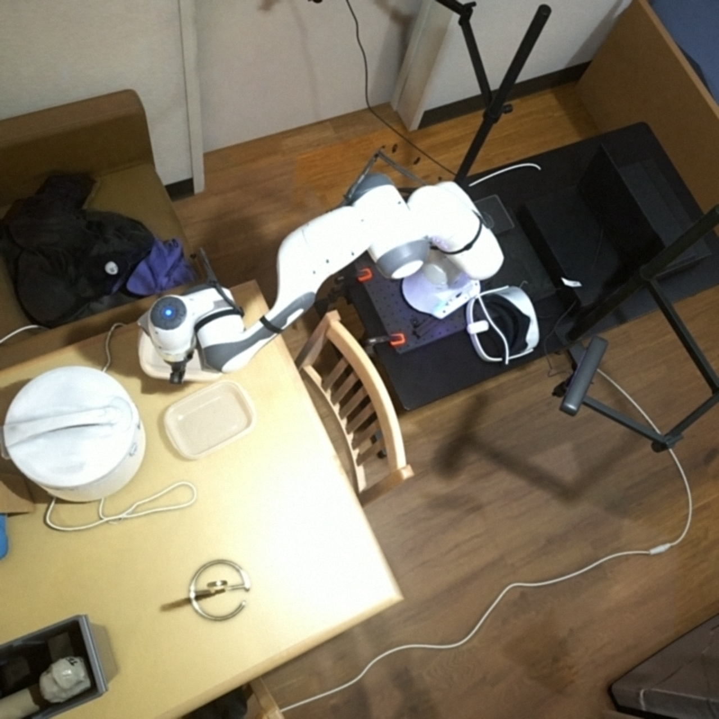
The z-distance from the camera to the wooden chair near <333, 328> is 1.85 meters.
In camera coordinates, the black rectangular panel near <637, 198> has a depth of 2.18 meters.
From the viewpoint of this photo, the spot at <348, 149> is 3.07 meters away.
